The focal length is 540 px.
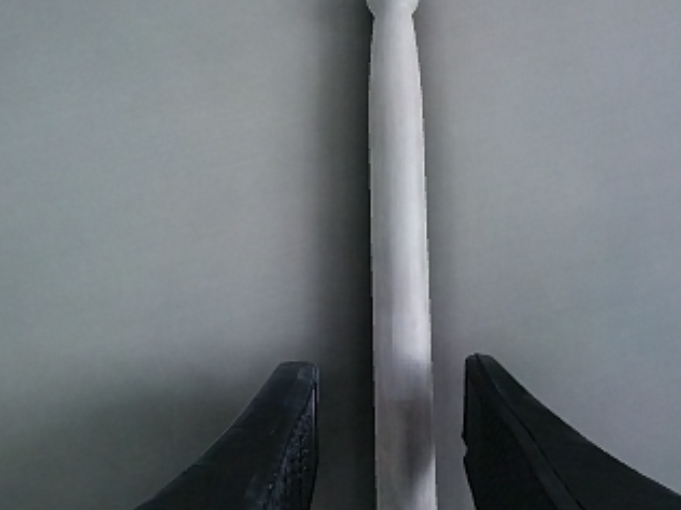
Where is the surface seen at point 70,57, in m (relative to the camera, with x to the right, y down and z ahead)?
(-0.074, -0.055, 0.154)

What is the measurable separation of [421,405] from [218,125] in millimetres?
91

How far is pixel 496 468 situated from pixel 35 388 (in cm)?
11.5

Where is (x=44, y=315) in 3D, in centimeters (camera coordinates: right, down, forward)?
(-7.5, 1.5, 14.7)

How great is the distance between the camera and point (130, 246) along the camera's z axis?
5.81 inches

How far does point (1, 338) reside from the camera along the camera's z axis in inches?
5.79

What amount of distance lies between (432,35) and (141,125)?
0.085 m

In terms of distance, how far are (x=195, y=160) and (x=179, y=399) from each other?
63mm

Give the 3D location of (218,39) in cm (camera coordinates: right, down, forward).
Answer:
(-3.3, -6.1, 15.2)

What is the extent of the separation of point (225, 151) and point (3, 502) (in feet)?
0.334

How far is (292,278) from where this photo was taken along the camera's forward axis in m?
0.145

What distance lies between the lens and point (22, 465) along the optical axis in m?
0.144

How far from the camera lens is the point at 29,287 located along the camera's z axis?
0.148 metres

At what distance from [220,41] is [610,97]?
112 mm

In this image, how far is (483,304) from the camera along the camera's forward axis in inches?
5.57

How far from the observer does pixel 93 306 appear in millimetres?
147

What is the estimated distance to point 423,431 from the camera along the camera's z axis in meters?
0.126

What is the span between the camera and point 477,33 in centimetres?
14.9
